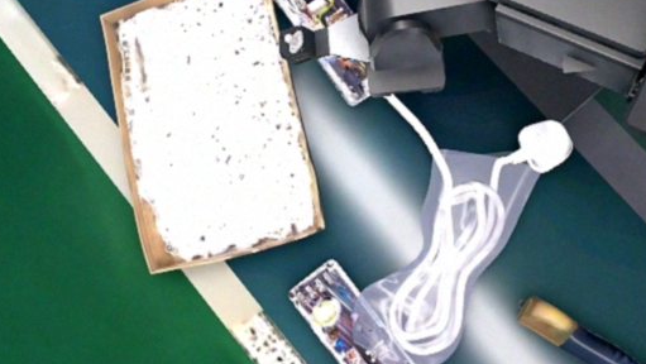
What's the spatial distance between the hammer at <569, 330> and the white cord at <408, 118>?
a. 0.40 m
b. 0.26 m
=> b
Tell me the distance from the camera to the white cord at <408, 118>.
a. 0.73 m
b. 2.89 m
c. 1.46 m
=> a
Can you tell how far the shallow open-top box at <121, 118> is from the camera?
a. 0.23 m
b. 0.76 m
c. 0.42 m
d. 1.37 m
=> b
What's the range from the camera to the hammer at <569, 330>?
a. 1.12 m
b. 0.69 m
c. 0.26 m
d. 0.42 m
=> b
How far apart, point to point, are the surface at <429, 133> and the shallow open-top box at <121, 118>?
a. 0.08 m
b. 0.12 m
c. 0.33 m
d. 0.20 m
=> c
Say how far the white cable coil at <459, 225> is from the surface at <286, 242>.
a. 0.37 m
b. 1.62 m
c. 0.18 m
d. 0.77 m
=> c
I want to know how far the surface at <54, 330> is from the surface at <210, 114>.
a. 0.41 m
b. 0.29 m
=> b
